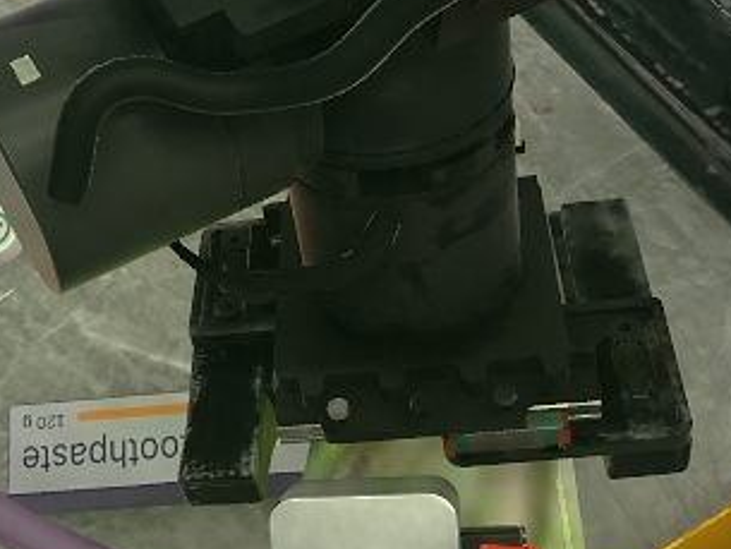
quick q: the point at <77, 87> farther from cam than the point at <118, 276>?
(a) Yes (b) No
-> b
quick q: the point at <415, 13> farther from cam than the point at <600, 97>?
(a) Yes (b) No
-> b
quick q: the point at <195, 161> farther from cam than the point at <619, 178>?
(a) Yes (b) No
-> b
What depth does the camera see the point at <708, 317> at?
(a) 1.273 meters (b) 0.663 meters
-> b
